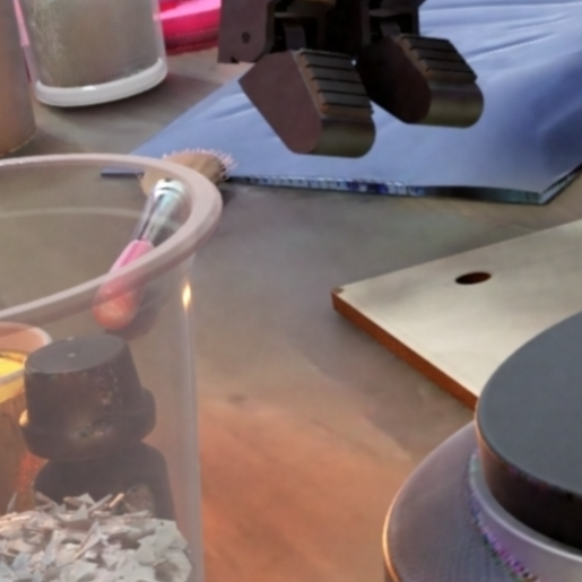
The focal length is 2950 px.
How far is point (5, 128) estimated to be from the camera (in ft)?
3.086

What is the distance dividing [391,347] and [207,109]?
248 mm

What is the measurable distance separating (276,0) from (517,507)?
330 mm

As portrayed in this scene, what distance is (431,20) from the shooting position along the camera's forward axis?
992 millimetres

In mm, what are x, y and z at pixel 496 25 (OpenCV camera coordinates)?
(67, -86, 960)

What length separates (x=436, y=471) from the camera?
1.497 feet

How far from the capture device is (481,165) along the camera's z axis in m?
0.823

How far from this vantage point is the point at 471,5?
3.297ft

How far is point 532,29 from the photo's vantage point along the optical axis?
3.072 feet

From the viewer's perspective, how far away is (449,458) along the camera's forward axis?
45.8 cm

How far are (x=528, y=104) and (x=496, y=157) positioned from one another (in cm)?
2.9

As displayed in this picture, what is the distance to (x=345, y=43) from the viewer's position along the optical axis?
0.757 metres

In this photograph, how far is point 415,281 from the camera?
741 mm

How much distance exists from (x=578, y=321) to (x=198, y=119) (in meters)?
0.471

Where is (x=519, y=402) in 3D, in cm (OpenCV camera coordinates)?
(3.4, 1.7, 44.3)

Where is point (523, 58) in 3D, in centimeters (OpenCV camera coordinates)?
(7.1, -7.1, 89.6)
